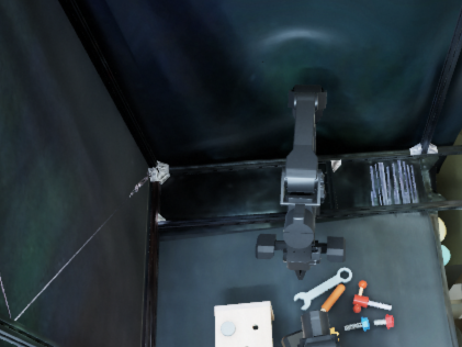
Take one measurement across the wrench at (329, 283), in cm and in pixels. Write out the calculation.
Actual size: about 14.1 cm
Edges: (304, 300), (349, 270)
Apparent size = sqrt((349 - 304)^2 + (300 - 270)^2) = 54 px
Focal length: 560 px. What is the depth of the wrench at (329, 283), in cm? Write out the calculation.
Depth = focal length * actual size / apparent size = 560 * 14.1 / 54 = 146.2 cm
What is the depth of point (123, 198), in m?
1.285
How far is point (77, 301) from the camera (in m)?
0.977
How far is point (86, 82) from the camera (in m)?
1.106
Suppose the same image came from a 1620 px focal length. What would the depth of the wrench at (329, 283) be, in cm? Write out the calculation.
Depth = focal length * actual size / apparent size = 1620 * 14.1 / 54 = 423.0 cm
